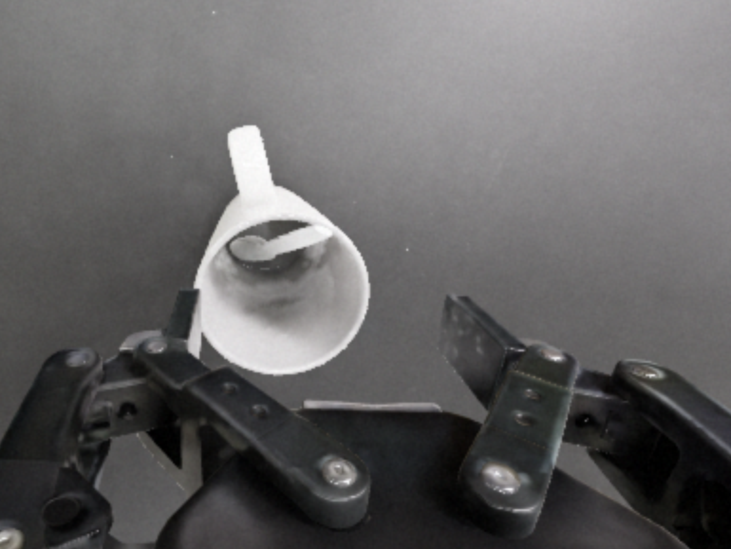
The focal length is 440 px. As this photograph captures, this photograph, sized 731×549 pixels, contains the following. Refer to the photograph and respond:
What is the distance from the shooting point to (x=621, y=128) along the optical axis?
1.232 ft

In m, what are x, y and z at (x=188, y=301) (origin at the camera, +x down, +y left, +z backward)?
(0.009, 0.059, -0.132)

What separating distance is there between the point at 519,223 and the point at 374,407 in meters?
0.304

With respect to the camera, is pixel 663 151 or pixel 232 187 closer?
pixel 232 187

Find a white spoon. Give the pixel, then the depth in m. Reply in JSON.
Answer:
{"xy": [308, 234], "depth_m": 0.206}

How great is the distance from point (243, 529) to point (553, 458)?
0.053m

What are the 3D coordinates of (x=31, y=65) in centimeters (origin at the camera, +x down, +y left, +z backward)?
(-14.0, 22.3, -23.8)

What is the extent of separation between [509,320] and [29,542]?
388mm

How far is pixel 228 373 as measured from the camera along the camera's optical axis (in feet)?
0.296

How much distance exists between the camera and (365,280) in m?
0.220

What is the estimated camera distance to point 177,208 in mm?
299

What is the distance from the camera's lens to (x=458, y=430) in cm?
9.9

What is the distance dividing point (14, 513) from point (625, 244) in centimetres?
42.9

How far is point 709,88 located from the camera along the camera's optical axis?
38.2 centimetres

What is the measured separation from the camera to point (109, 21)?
246mm

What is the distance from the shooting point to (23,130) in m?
0.248

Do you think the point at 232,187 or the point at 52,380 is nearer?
the point at 52,380
